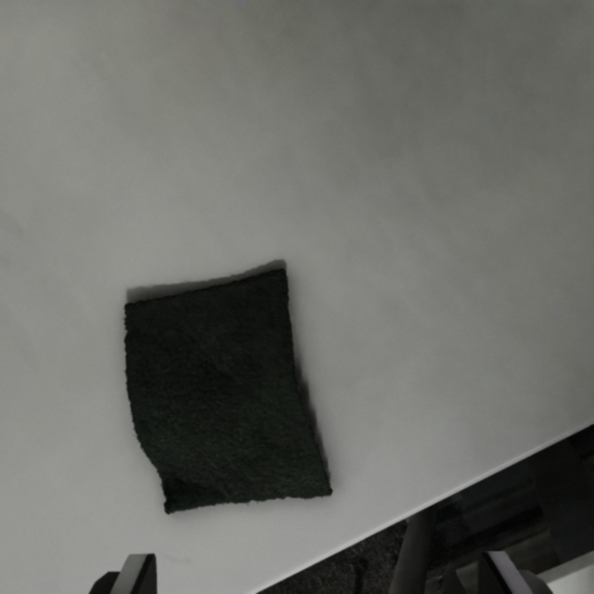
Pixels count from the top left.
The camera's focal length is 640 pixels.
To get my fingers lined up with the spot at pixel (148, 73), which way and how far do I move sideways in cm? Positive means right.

-10.8

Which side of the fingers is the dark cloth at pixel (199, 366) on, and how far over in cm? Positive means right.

-6.8

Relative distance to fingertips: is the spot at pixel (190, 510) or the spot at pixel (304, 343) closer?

spot at pixel (304, 343)

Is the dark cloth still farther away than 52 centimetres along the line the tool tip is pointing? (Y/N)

N.

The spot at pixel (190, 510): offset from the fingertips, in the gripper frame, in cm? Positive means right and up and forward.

[-7.8, -10.4, 23.9]

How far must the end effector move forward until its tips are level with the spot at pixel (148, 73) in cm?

28.6

